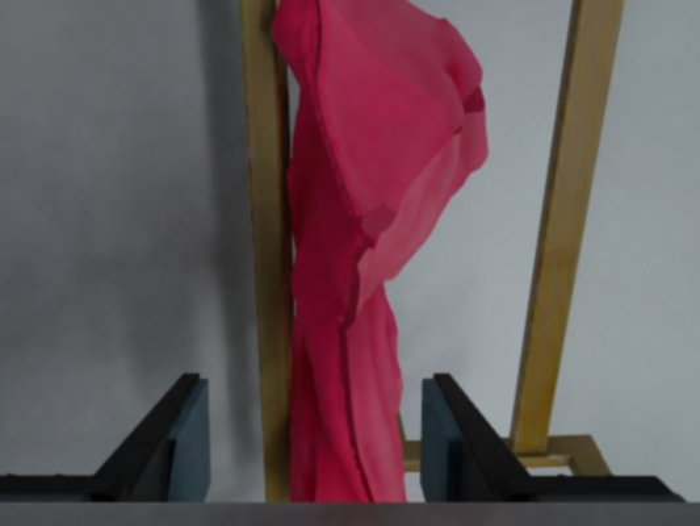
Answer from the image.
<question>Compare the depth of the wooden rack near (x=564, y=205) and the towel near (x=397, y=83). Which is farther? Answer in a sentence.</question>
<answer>In terms of distance to the camera, between the wooden rack near (x=564, y=205) and the towel near (x=397, y=83) the larger belongs to the wooden rack.</answer>
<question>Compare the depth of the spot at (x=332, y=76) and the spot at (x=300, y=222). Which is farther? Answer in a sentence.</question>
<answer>In terms of distance to the camera, between the spot at (x=332, y=76) and the spot at (x=300, y=222) the larger belongs to the spot at (x=300, y=222).</answer>
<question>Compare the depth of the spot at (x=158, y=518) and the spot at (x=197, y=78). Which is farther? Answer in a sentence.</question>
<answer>In terms of distance to the camera, between the spot at (x=158, y=518) and the spot at (x=197, y=78) the larger belongs to the spot at (x=197, y=78).</answer>
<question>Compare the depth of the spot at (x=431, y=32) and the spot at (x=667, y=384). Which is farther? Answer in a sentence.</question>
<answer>In terms of distance to the camera, between the spot at (x=431, y=32) and the spot at (x=667, y=384) the larger belongs to the spot at (x=667, y=384).</answer>
